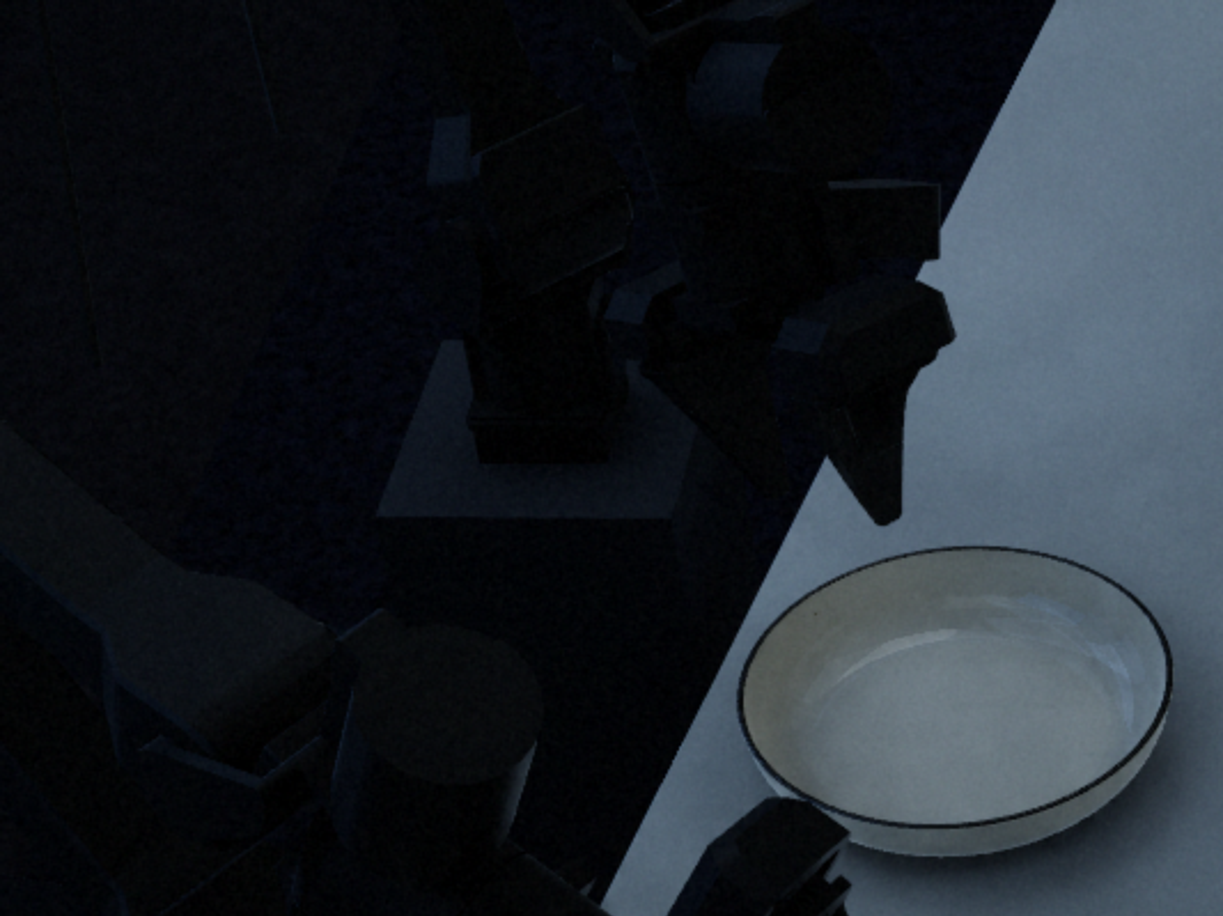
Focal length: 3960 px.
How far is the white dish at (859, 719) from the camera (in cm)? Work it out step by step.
Actual span ~ 17.7 cm
Opposite edges: (737, 701), (1169, 701)
Span in the image = 1169 - 737 = 432 px
Depth = focal length * actual span / span in the image = 3960 * 17.7 / 432 = 162.2 cm
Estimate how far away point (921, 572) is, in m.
1.695
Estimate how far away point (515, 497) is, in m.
1.824
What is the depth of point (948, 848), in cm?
156.1
